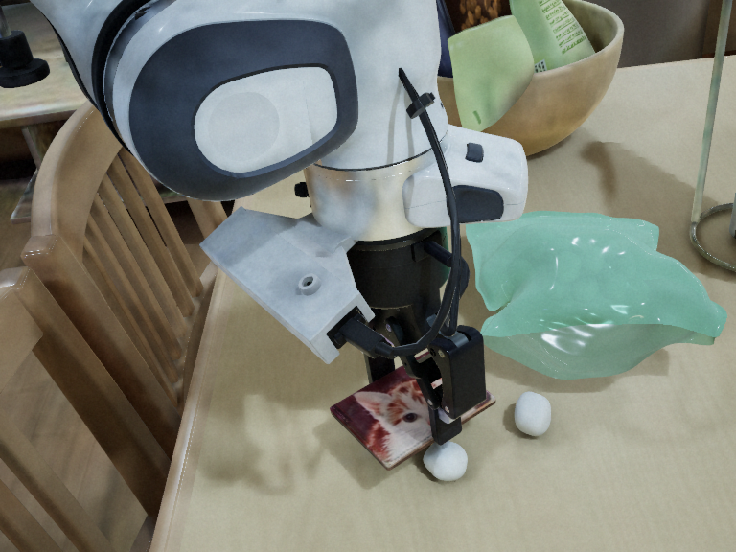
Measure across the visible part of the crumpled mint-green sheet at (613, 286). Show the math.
Physical span ≈ 16.5 cm
Edge pixels: (486, 306), (694, 275)
Apparent span = sqrt((694 - 486)^2 + (306 - 275)^2) = 210 px
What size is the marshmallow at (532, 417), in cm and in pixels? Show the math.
Physical span ≈ 3.3 cm
Edge pixels: (532, 392), (532, 436)
Apparent span = 436 - 392 = 44 px
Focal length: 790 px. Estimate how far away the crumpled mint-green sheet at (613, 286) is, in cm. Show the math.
Depth = focal length * physical span / apparent span = 790 * 16.5 / 210 = 62.1 cm
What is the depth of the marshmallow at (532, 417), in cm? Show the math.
Depth = focal length * physical span / apparent span = 790 * 3.3 / 44 = 59.2 cm
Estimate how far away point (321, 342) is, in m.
0.40
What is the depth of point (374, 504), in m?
0.56
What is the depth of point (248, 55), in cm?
34.9
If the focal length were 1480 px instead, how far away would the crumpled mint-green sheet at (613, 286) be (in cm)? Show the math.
Depth = focal length * physical span / apparent span = 1480 * 16.5 / 210 = 116.3 cm
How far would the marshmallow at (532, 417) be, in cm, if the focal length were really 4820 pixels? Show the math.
Depth = focal length * physical span / apparent span = 4820 * 3.3 / 44 = 361.5 cm
